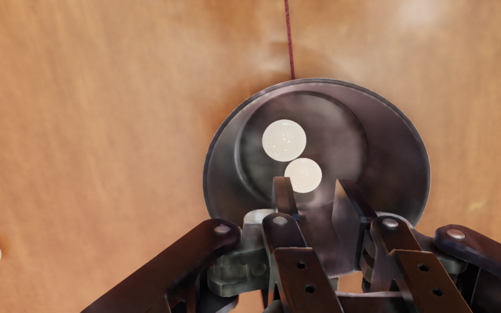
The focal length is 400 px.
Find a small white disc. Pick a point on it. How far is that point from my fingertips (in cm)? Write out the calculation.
Where the fingertips would meet: at (309, 198), depth: about 17.3 cm
Small white disc: at (305, 169), depth: about 18.7 cm
Ahead = object depth - fingertip depth = 18.7 - 17.3 = 1.4 cm
Right of the fingertips: about 0.0 cm
Down from the fingertips: about -1.2 cm
Total distance = sqrt(ahead^2 + right^2 + down^2) = sqrt(1.4^2 + 0.0^2 + (-1.2)^2) = 1.8 cm
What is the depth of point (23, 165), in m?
0.20
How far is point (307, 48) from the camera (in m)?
0.18
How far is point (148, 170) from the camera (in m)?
0.20
